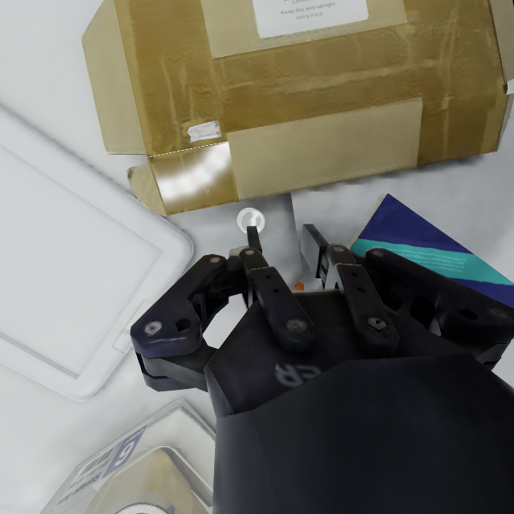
Along the tool axis, the brown cardboard box at (218, 121) sits beyond the tool tip by 0.027 metres.
Compared with the jaws, the surface at (114, 82) is off to the left.
From the fingertips, the distance to the surface at (23, 113) comes to 0.249 metres.
In its own frame, the gripper should go toward the brown cardboard box at (218, 121) by 0.042 metres left and 0.074 metres up.
The forward offset of the surface at (114, 82) from the gripper's fingertips along the gripper's axis is 0.047 metres.
